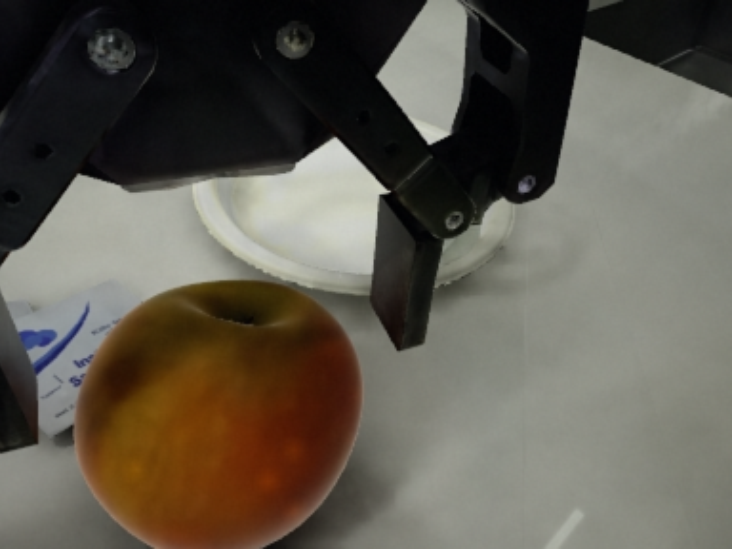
1. please estimate depth for the red apple at pixel (225, 458)
I need it in cm. Number only.
14.2
2. Okay, point (515, 286) versus point (302, 488): which one's closer to the camera?
point (302, 488)
3. point (305, 168) further than 49 cm from cam
Yes or no?
No
4. Distance of the red apple at pixel (225, 458) relative to point (305, 168)? I need it in cm. Number only.
20.7
